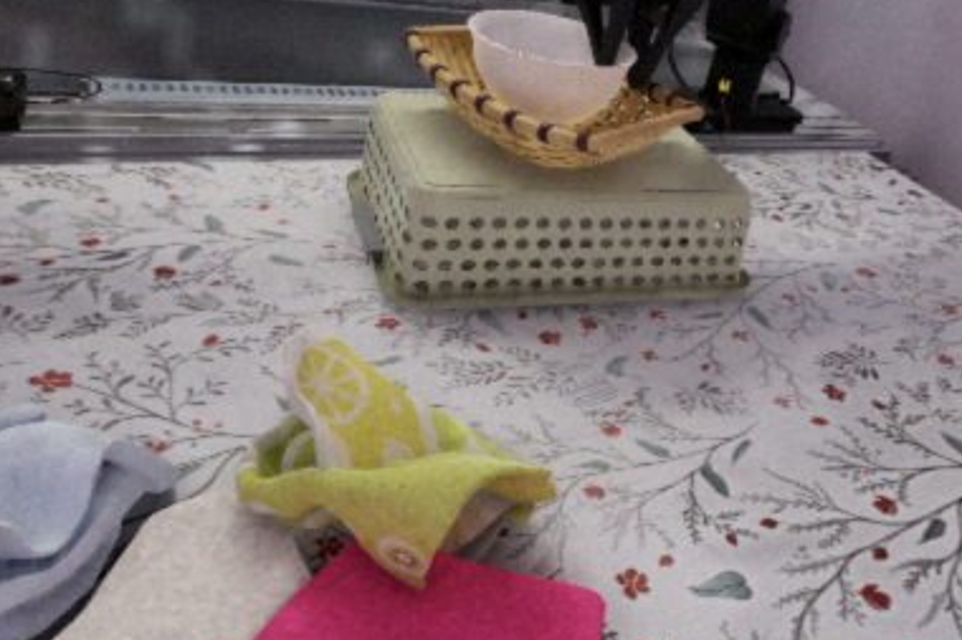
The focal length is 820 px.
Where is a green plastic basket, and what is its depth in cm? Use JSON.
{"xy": [662, 175], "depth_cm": 60.3}
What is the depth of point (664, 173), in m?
0.608
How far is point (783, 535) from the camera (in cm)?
44.4
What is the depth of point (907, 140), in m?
1.046
